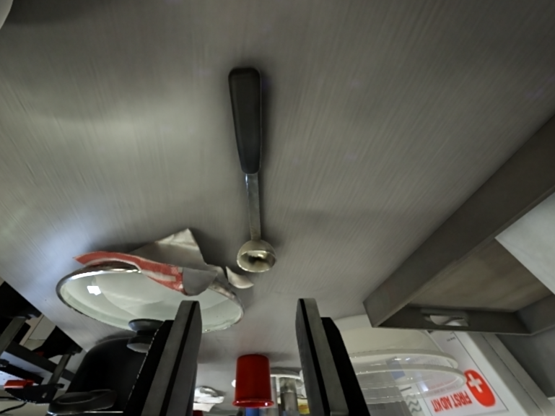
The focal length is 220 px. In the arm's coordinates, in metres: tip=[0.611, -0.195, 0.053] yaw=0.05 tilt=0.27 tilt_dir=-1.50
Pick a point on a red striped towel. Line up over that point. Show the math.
Red striped towel: pixel (185, 276)
Spot straight below the gripper: (249, 174)
Error right in the picture ≈ -0.066 m
Error up in the picture ≈ -0.109 m
Picture right, in the arm's axes = (cos(yaw), sin(yaw)) = (cos(0.05), sin(0.05)) = (0.999, 0.050)
Picture up, in the arm's axes = (-sin(yaw), cos(yaw)) = (-0.050, 0.999)
Move = error right × picture right + error up × picture up = -0.066 × (0.999, 0.050) + (-0.109) × (-0.050, 0.999) = (-0.060, -0.112) m
Goal = tip + move = (0.611, -0.195) + (-0.060, -0.112) = (0.551, -0.307) m
Distance to move = √((-0.060)² + (-0.112)²) = 0.127 m
Lined up already (within 0.02 m)? 0.127 ≥ 0.02, so no
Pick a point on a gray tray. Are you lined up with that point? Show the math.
Gray tray: pixel (468, 267)
Spot straight below the gripper: (249, 174)
Error right in the picture ≈ 0.273 m
Error up in the picture ≈ -0.150 m
Picture right, in the arm's axes = (cos(yaw), sin(yaw)) = (cos(0.05), sin(0.05)) = (0.999, 0.050)
Picture up, in the arm's axes = (-sin(yaw), cos(yaw)) = (-0.050, 0.999)
Move = error right × picture right + error up × picture up = 0.273 × (0.999, 0.050) + (-0.150) × (-0.050, 0.999) = (0.280, -0.136) m
Goal = tip + move = (0.611, -0.195) + (0.280, -0.136) = (0.891, -0.331) m
Distance to move = √(0.280² + (-0.136)²) = 0.311 m
Lined up (within 0.02 m)? 0.311 ≥ 0.02, so no
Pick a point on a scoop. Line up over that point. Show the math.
Scoop: pixel (238, 81)
Spot straight below the gripper: (249, 174)
Error right in the picture ≈ -0.005 m
Error up in the picture ≈ 0.070 m
Picture right, in the arm's axes = (cos(yaw), sin(yaw)) = (cos(0.05), sin(0.05)) = (0.999, 0.050)
Picture up, in the arm's axes = (-sin(yaw), cos(yaw)) = (-0.050, 0.999)
Move = error right × picture right + error up × picture up = -0.005 × (0.999, 0.050) + 0.070 × (-0.050, 0.999) = (-0.008, 0.070) m
Goal = tip + move = (0.611, -0.195) + (-0.008, 0.070) = (0.603, -0.125) m
Distance to move = √((-0.008)² + 0.070²) = 0.070 m
Lined up already (within 0.02 m)? 0.070 ≥ 0.02, so no
